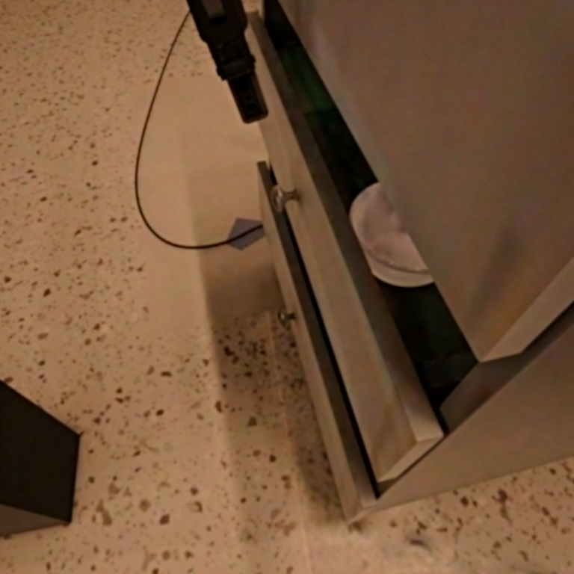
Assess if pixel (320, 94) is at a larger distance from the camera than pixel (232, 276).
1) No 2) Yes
1
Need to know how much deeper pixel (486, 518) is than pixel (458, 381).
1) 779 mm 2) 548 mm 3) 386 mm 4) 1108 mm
3
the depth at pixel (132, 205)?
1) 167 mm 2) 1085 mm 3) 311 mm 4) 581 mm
2
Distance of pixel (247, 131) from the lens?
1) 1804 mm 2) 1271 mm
2
